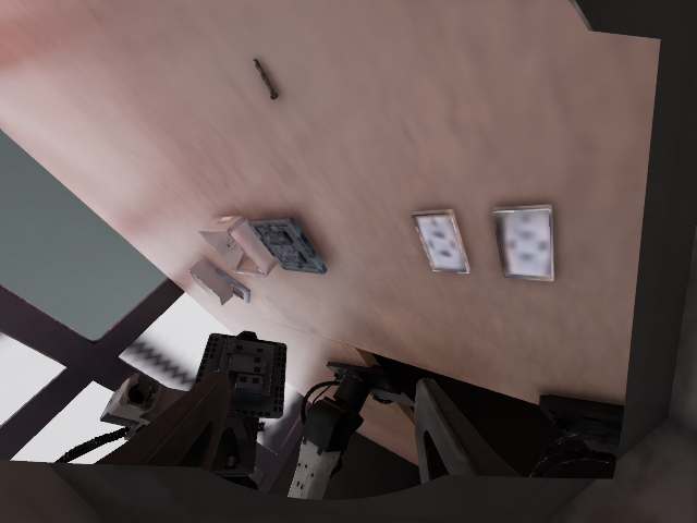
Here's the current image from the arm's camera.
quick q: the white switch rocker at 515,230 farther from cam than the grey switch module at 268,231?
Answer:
nope
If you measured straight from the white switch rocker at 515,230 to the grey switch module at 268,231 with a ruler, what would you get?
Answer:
~10.2 inches
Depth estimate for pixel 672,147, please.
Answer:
~0.5 inches
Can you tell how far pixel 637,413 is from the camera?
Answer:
~0.6 inches
